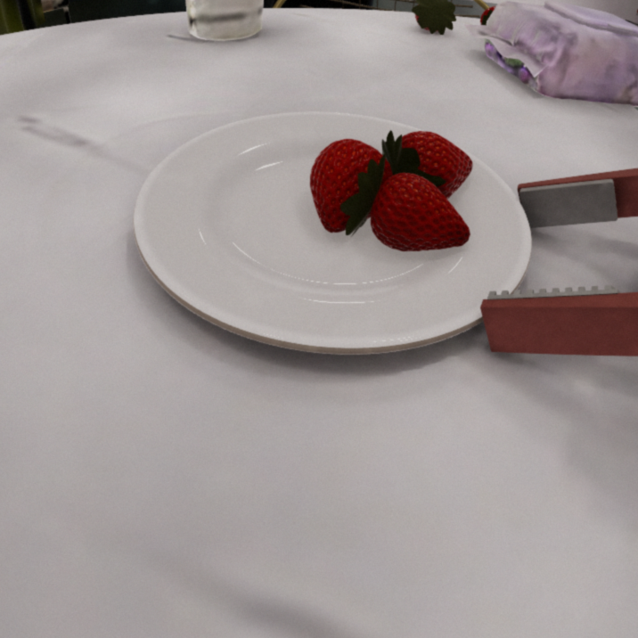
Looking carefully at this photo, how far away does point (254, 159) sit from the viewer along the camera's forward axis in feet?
0.737

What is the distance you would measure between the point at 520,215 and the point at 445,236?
43 millimetres

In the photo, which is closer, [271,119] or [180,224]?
[180,224]

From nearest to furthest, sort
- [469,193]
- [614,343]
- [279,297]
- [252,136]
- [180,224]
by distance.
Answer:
[614,343]
[279,297]
[180,224]
[469,193]
[252,136]

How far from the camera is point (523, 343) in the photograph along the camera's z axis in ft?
0.497

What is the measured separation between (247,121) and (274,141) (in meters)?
0.020

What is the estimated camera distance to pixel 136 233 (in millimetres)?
173

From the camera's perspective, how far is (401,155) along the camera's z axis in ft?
0.629

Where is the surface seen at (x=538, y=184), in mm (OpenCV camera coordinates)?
(92, -55, 197)

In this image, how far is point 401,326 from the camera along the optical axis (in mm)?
151

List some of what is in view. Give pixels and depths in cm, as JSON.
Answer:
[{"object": "strawberry", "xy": [393, 214], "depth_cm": 17.4}]

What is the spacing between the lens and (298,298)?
0.524 ft

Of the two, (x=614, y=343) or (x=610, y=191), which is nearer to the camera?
(x=614, y=343)

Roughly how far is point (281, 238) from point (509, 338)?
9.0 cm

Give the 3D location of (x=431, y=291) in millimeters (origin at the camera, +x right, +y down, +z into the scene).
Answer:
(36, -9, 165)

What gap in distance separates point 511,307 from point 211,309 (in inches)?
3.48

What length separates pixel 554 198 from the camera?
0.193 m

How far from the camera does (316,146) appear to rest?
23.6cm
